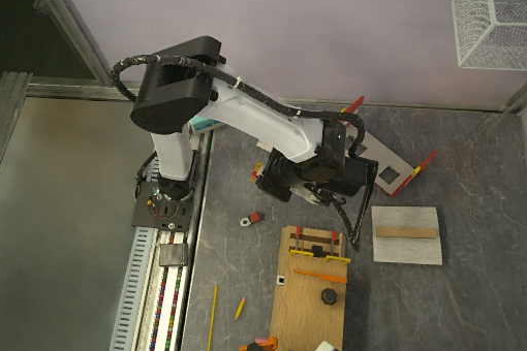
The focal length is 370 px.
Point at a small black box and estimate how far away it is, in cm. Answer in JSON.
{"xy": [167, 255], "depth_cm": 78.1}
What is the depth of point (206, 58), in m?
0.467
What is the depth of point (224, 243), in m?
0.798
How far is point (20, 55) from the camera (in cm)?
207.4
